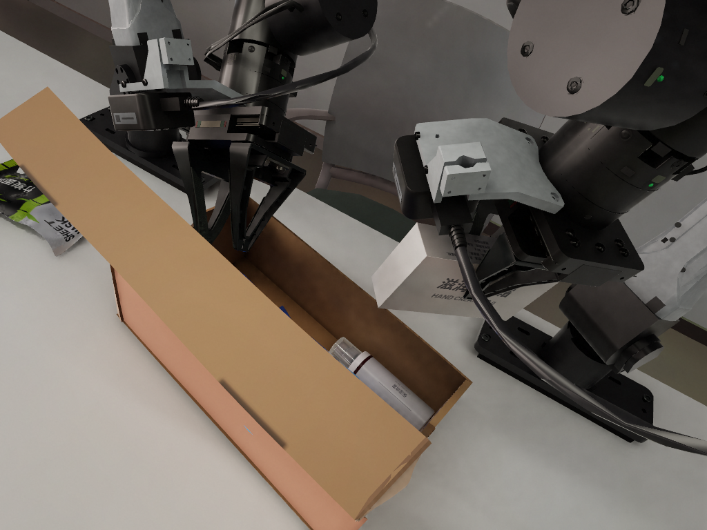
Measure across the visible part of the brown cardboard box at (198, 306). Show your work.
Actual size ≈ 17.6 cm
Opposite edges: (154, 358), (276, 218)
Size in pixels = √((276 − 154)² + (358 − 218)²) = 186 px
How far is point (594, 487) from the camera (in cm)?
46.6
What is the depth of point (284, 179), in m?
0.38
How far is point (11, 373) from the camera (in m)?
0.41
